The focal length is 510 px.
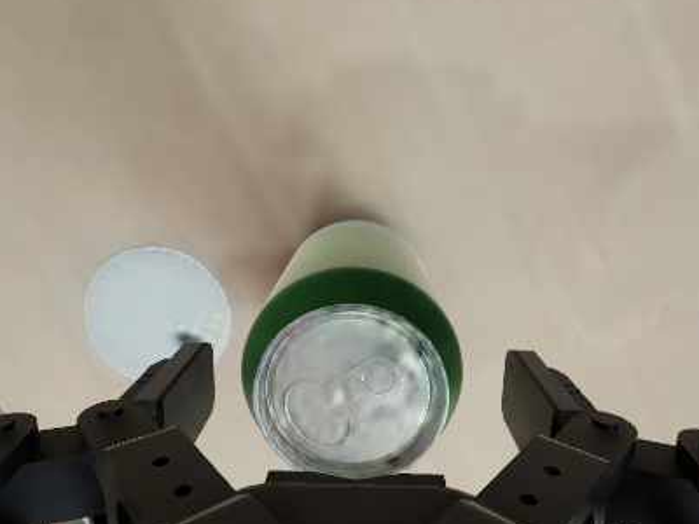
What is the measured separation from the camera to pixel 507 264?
0.795ft

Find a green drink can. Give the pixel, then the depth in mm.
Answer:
(371, 308), 130 mm

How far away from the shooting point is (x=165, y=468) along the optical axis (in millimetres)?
79

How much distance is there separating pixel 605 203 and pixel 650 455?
0.16m

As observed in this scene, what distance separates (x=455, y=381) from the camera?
0.14 m

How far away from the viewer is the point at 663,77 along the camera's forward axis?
22.2 centimetres

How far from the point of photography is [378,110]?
0.748 ft

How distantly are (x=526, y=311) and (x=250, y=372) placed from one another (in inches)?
6.09

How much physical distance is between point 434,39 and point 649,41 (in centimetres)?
9.3

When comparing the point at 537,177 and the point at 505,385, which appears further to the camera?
the point at 537,177

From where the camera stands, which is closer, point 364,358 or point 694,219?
point 364,358

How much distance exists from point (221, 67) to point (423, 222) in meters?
0.11

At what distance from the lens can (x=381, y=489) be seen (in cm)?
8.4

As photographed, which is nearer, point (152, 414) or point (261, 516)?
point (261, 516)

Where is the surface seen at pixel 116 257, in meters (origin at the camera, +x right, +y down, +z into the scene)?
(-0.110, -0.002, 0.244)

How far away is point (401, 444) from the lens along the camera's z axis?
143mm

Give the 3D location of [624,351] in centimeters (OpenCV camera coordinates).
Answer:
(13.7, 4.5, 25.1)

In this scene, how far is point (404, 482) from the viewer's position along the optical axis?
0.287 feet
